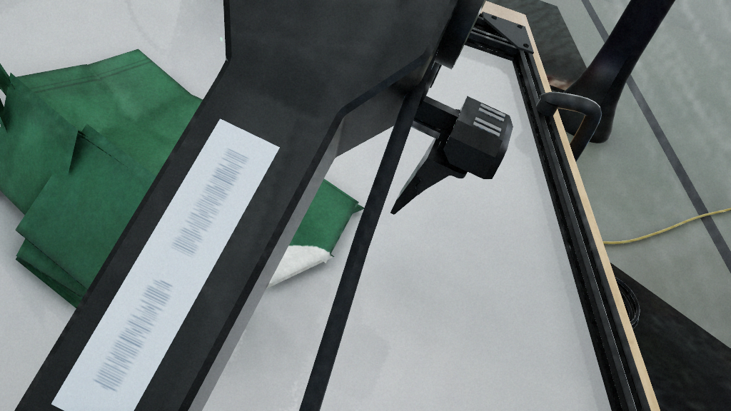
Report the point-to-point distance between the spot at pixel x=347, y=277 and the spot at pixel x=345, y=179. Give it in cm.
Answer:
46.2 centimetres.
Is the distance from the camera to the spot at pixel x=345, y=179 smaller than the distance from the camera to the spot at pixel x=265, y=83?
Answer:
No.
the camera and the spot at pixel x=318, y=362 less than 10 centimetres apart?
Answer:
No.
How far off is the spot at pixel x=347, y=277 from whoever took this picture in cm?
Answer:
23.7 centimetres.
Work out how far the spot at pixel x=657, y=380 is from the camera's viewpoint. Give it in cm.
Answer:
104.7 centimetres.
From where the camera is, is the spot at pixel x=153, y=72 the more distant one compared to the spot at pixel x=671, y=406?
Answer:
No.
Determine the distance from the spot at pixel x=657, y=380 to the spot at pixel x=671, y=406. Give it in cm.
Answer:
4.0 centimetres.
